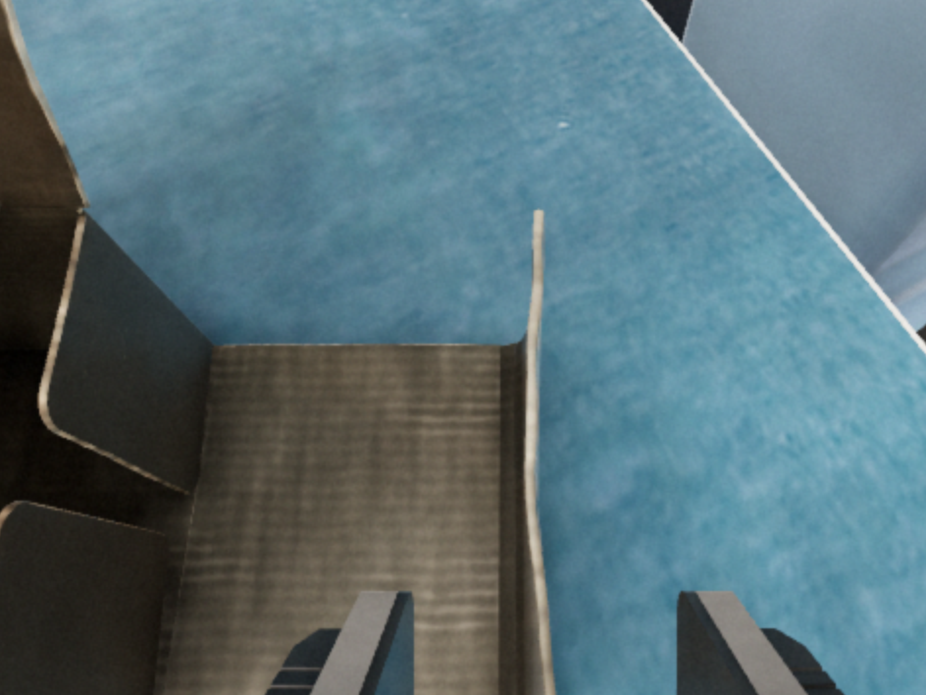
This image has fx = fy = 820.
Input: Report the horizontal and vertical correction that brings the gripper in line with pixel (781, 419). A rough figure will do.
Output: right 7 cm; up 1 cm
Input: aligned with pixel (465, 564) within 2 cm? Write 1 for yes and 0 for no.
Output: 0
Input: How far forward of the tool tip is pixel (465, 564), along the tool axis? A rough figure will do.
Output: ~11 cm
Input: tcp to pixel (781, 419) along the approach axis, how far
A rough figure will do.
Output: ~13 cm
